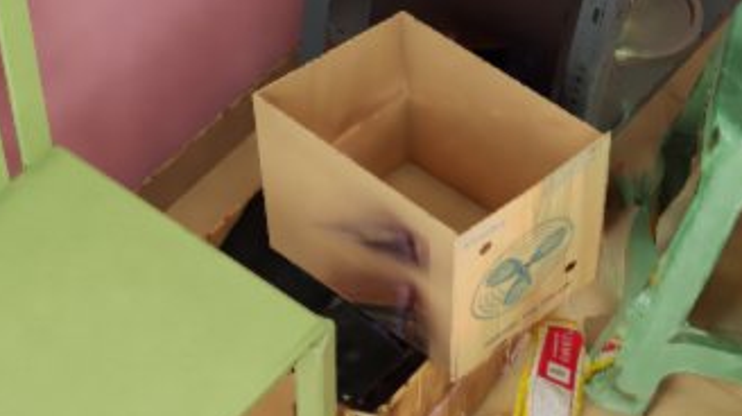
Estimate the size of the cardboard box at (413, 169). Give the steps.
Physical span ≈ 45.9 cm
Edge pixels: (285, 75), (578, 291)
Apparent span = √((578 − 285)² + (291 − 75)²) = 364 px
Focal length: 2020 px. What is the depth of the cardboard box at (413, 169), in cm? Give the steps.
Distance = focal length × physical span / apparent span = 2020 × 45.9 / 364 = 254.7 cm
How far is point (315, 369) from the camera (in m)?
2.238
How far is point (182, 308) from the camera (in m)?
2.204
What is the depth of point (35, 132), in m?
2.289
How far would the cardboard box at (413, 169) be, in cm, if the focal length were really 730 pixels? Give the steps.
Distance = focal length × physical span / apparent span = 730 × 45.9 / 364 = 92.1 cm
